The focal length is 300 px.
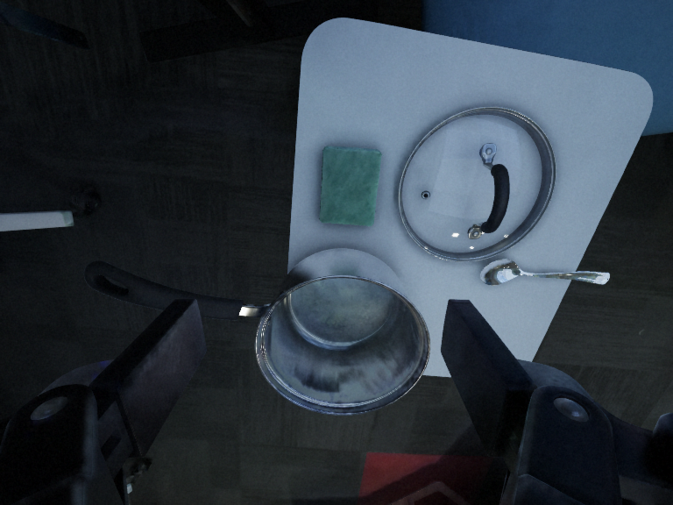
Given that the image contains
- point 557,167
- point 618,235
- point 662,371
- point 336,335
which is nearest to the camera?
point 557,167

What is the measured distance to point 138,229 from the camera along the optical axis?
1014 millimetres

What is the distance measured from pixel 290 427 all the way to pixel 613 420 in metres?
1.550

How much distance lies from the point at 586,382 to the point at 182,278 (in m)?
1.675

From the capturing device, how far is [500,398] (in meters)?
0.065

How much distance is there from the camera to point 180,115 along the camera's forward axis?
87.8cm

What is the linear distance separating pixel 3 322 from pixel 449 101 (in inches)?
66.63

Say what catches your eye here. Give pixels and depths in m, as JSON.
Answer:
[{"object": "glass lid", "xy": [448, 191], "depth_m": 0.313}, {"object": "black handled steel pot", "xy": [348, 330], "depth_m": 0.408}, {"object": "green sponge", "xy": [342, 181], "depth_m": 0.319}, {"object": "silver spoon", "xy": [497, 273], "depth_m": 0.376}]

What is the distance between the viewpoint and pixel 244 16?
0.318 meters

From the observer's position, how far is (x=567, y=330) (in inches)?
45.79

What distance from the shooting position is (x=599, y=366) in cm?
123.2

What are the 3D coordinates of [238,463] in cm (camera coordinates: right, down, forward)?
(-47.9, 103.3, 147.9)

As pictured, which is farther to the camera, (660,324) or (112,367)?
(660,324)

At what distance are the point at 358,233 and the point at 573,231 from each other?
254mm

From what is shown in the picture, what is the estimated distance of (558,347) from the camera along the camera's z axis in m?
1.196

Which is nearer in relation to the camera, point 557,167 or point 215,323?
point 557,167

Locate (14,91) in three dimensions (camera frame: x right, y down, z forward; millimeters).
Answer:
(-914, -457, 857)

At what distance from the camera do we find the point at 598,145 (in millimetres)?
320
